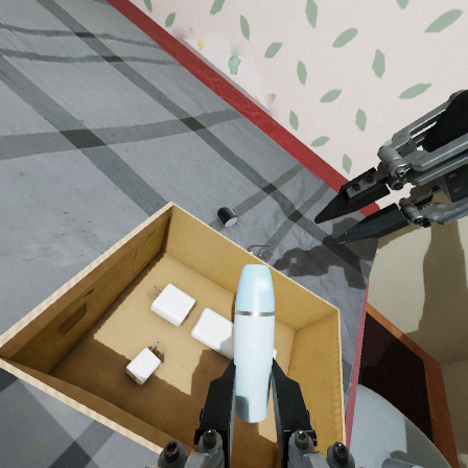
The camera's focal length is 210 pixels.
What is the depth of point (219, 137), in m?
0.663
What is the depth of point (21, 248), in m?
0.284
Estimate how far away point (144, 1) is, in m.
1.066
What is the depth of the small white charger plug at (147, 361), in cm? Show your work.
Physical span: about 2.8 cm
Opposite edges: (139, 353), (155, 369)
Span in pixels = sqrt((155 - 139)^2 + (369 - 353)^2) = 23 px
Distance = focal length * physical span / span in pixels = 210 * 2.8 / 23 = 25.6 cm
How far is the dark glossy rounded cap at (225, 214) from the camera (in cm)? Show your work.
Physical span: about 4.6 cm
Opposite edges: (220, 208), (233, 224)
Span in pixels = sqrt((233 - 220)^2 + (224 - 208)^2) = 21 px
Distance = focal length * physical span / span in pixels = 210 * 4.6 / 21 = 46.0 cm
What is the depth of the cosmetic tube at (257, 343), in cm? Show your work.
Physical span: about 2.4 cm
Opposite edges: (234, 343), (273, 343)
Span in pixels = 273 - 234 = 39 px
Distance = focal length * physical span / span in pixels = 210 * 2.4 / 39 = 12.9 cm
